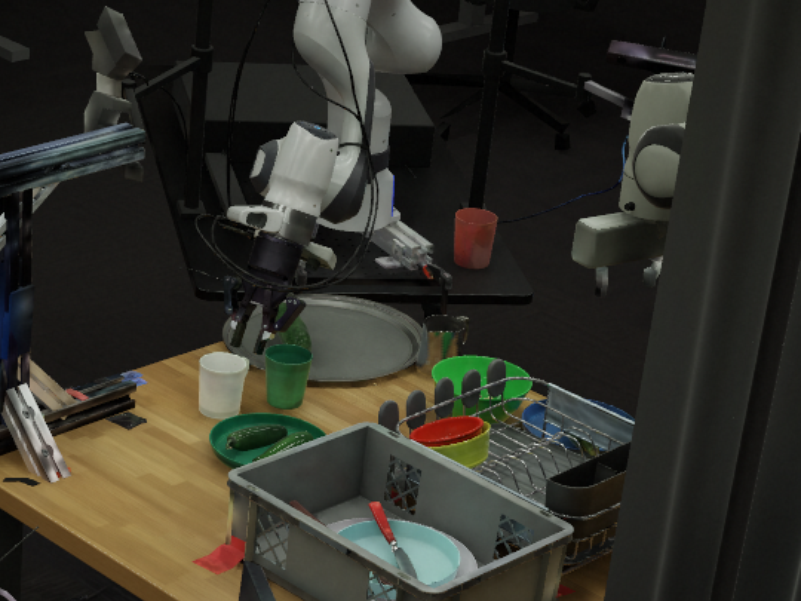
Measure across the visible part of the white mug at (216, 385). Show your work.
Actual span ≈ 6.8 cm
Edges: (198, 385), (242, 385)
Apparent span = 242 − 198 = 44 px
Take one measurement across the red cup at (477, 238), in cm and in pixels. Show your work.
Actual span ≈ 6.9 cm
Edges: (455, 237), (493, 239)
Apparent span = √((493 − 455)² + (239 − 237)²) = 38 px
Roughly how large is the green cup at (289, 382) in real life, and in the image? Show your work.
Actual span ≈ 10.6 cm
Edges: (289, 344), (289, 409)
Apparent span = 409 − 344 = 65 px
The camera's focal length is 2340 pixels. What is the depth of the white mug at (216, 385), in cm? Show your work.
Depth = focal length × actual span / apparent span = 2340 × 6.8 / 44 = 361.6 cm
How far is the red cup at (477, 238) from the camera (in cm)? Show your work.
Depth = focal length × actual span / apparent span = 2340 × 6.9 / 38 = 424.9 cm
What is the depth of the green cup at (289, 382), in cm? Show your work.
Depth = focal length × actual span / apparent span = 2340 × 10.6 / 65 = 381.6 cm
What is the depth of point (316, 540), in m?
3.119
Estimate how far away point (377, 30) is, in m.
3.958
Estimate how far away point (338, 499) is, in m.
3.396
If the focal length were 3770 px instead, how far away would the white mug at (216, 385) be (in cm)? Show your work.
Depth = focal length × actual span / apparent span = 3770 × 6.8 / 44 = 582.6 cm
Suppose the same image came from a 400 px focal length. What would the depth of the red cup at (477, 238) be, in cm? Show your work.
Depth = focal length × actual span / apparent span = 400 × 6.9 / 38 = 72.6 cm
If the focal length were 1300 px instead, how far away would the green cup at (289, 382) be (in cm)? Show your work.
Depth = focal length × actual span / apparent span = 1300 × 10.6 / 65 = 212.0 cm
